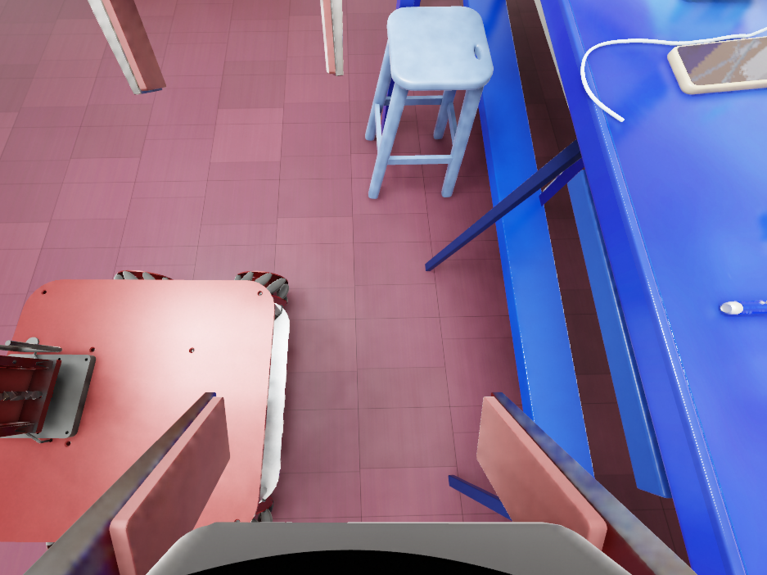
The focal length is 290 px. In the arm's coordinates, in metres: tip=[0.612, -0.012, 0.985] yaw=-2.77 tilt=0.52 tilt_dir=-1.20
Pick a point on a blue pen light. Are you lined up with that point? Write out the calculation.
Blue pen light: pixel (730, 310)
Where the gripper would land: (348, 390)
Gap right in the picture ~ 0.371 m
Gap up in the picture ~ 0.085 m
Picture right, in the arm's axes = (cos(yaw), sin(yaw)) = (cos(-2.77), sin(-2.77)) = (-0.932, -0.363)
Picture up, in the arm's axes = (-sin(yaw), cos(yaw)) = (0.363, -0.932)
Move = gap right * picture right + gap up * picture up = 0.371 * (-0.932, -0.363) + 0.085 * (0.363, -0.932) = (-0.315, -0.214) m
Target = tip + move = (0.612, -0.012) + (-0.315, -0.214) = (0.297, -0.226) m
Distance to move = sqrt((-0.315)**2 + (-0.214)**2) = 0.381 m
Lined up (within 0.02 m)? 0.381 >= 0.02, so no
